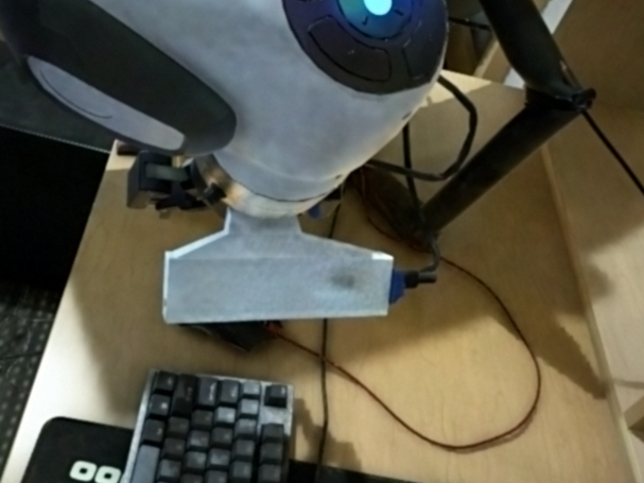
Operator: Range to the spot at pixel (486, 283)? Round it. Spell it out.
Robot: Eighty-three centimetres.
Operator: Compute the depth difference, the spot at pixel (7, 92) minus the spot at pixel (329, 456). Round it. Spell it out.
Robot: Sixty-four centimetres.
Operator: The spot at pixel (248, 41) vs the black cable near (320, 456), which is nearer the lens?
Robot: The spot at pixel (248, 41).
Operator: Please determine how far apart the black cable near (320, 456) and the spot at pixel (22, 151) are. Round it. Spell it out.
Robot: Ninety-one centimetres.
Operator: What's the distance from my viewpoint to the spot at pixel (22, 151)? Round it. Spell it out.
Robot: One hundred twenty-six centimetres.
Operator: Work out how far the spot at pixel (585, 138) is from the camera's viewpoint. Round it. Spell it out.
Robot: One hundred six centimetres.
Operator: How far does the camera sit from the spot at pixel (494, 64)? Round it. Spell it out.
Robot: One hundred ninety centimetres.
